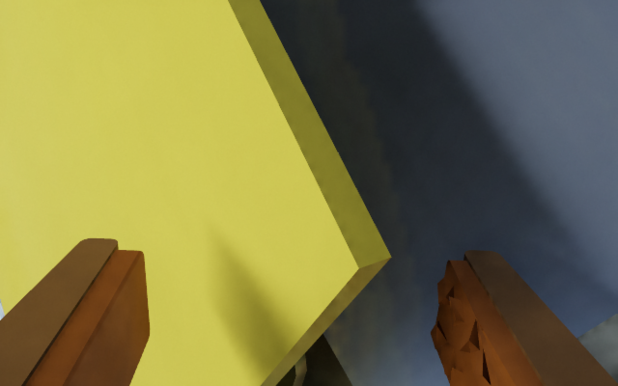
**How far is the spot at <152, 56> from where the picture was taken?
A) 0.141 m B) 0.075 m C) 0.263 m D) 0.490 m**
B

**Compare the depth of the spot at <162, 304> and the spot at <22, 47>; which is closer to the camera?
A) the spot at <22, 47> B) the spot at <162, 304>**
B

**Give the depth of the spot at <170, 153> relative to the camera.
A) 0.077 m B) 0.204 m C) 0.047 m D) 0.125 m**
A

**Please tell me the depth of the spot at <203, 75> as seen from the camera.
A) 0.034 m B) 0.018 m C) 0.063 m**
C

**Say whether the spot at <149, 27> is located less than 0.05 m from the camera that shot this.
A) No B) Yes**
A

**Depth to the spot at <228, 55>, please.
A) 0.110 m B) 0.404 m C) 0.211 m D) 0.057 m**
D

